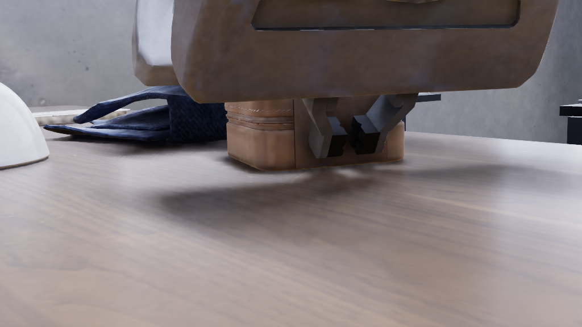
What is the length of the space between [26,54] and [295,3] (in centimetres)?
110.4

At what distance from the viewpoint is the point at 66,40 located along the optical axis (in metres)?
1.294

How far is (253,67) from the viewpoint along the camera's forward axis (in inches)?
11.64

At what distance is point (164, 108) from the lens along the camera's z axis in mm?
631

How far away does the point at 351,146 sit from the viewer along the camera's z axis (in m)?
0.376

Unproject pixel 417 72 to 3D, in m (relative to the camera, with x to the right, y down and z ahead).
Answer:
(0.065, -0.047, 0.329)

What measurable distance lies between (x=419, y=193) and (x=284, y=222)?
0.262 ft

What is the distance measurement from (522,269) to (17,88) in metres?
1.231

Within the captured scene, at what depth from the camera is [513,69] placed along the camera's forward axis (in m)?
0.350

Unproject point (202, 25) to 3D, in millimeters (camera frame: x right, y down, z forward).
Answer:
(-37, -58, 271)

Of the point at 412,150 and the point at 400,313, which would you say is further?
the point at 412,150

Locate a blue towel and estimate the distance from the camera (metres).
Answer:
(198, 123), 0.528 metres

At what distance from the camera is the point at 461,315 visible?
15.2cm

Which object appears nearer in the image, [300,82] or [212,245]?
[212,245]

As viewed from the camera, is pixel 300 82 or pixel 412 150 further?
pixel 412 150

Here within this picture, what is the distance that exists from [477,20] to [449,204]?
0.107 meters

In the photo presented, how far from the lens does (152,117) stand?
0.584 meters

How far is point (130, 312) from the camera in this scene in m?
0.161
